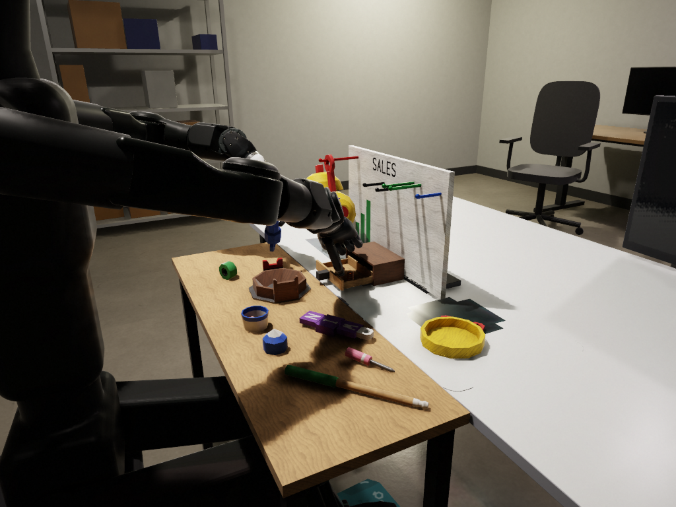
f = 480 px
In this image, the depth of the cap at (276, 338) is roughly 78.0 centimetres.
In camera coordinates, the brown octagonal holder at (290, 281) has a depth of 95.1 centimetres.
The cup at (247, 321) lies at roughly 84.5 centimetres from the camera.
